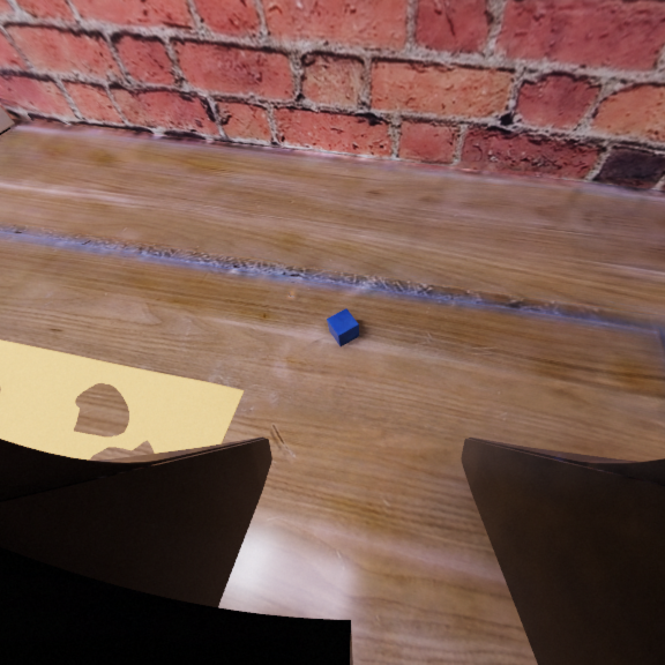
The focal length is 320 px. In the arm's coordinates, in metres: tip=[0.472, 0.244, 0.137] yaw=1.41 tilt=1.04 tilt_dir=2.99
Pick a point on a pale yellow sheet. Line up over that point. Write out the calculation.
Pale yellow sheet: at (30, 423)
Spot straight below the gripper: (370, 491)
Gap right in the picture ≈ -0.332 m
Gap up in the picture ≈ 0.063 m
Picture right, in the arm's axes = (cos(yaw), sin(yaw)) = (cos(1.41), sin(1.41)) = (0.160, 0.987)
Picture up, in the arm's axes = (-sin(yaw), cos(yaw)) = (-0.987, 0.160)
Move = gap right × picture right + gap up × picture up = -0.332 × (0.160, 0.987) + 0.063 × (-0.987, 0.160) = (-0.115, -0.318) m
Target = tip + move = (0.472, 0.244) + (-0.115, -0.318) = (0.357, -0.074) m
Length of the move = √((-0.115)² + (-0.318)²) = 0.338 m
Lined up already (within 0.02 m)? 0.338 ≥ 0.02, so no
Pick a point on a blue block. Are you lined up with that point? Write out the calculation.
Blue block: at (346, 326)
Spot straight below the gripper: (370, 491)
Gap right in the picture ≈ -0.023 m
Gap up in the picture ≈ 0.153 m
Picture right, in the arm's axes = (cos(yaw), sin(yaw)) = (cos(1.41), sin(1.41)) = (0.160, 0.987)
Picture up, in the arm's axes = (-sin(yaw), cos(yaw)) = (-0.987, 0.160)
Move = gap right × picture right + gap up × picture up = -0.023 × (0.160, 0.987) + 0.153 × (-0.987, 0.160) = (-0.155, 0.002) m
Target = tip + move = (0.472, 0.244) + (-0.155, 0.002) = (0.317, 0.246) m
Length of the move = √((-0.155)² + 0.002²) = 0.155 m
Lined up (within 0.02 m)? 0.155 ≥ 0.02, so no
